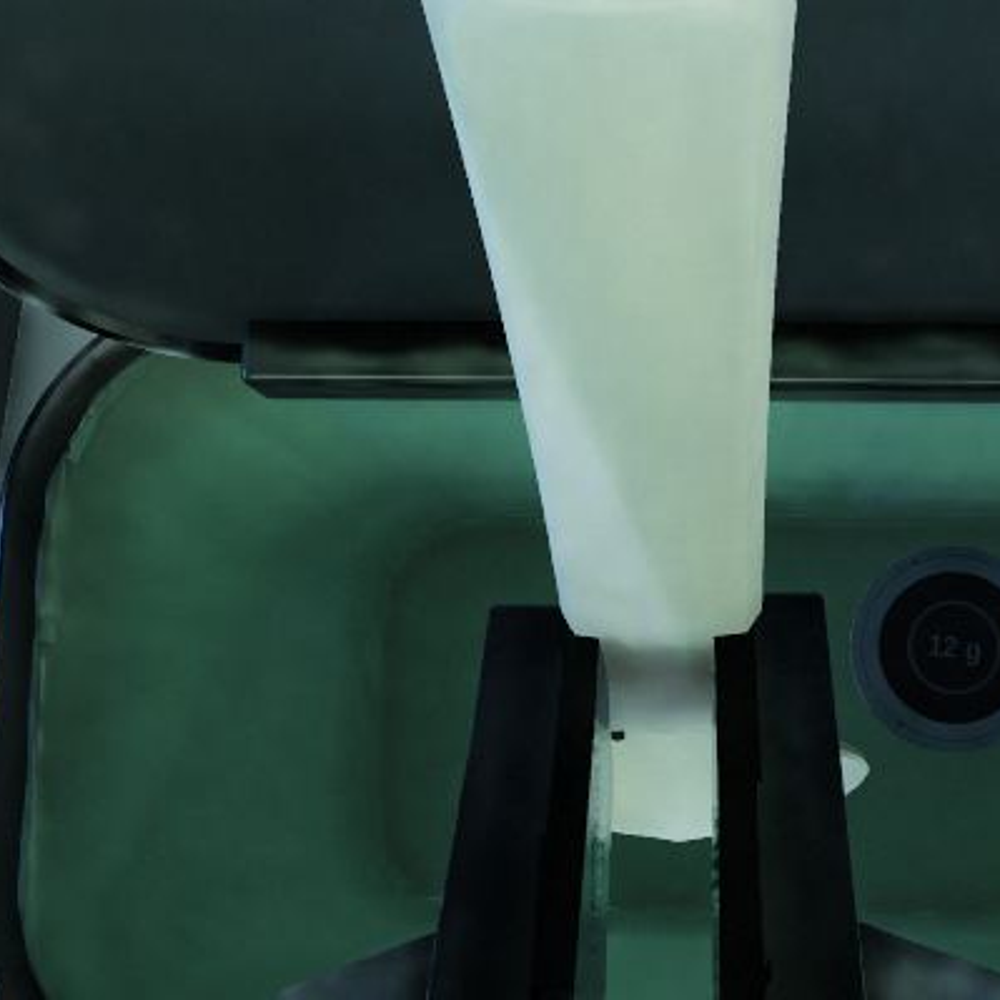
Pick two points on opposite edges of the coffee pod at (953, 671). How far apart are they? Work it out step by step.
True size ≈ 5.1 cm
Endpoints: (953, 543), (953, 751)
Apparent size = 751 - 543 = 208 px
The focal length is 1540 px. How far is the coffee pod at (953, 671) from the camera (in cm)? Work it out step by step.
Depth = focal length * true size / apparent size = 1540 * 5.1 / 208 = 37.8 cm
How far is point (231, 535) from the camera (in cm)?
30.1
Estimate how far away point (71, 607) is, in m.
0.231
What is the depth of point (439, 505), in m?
0.390
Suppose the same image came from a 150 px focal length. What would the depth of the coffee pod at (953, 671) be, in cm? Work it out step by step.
Depth = focal length * true size / apparent size = 150 * 5.1 / 208 = 3.7 cm
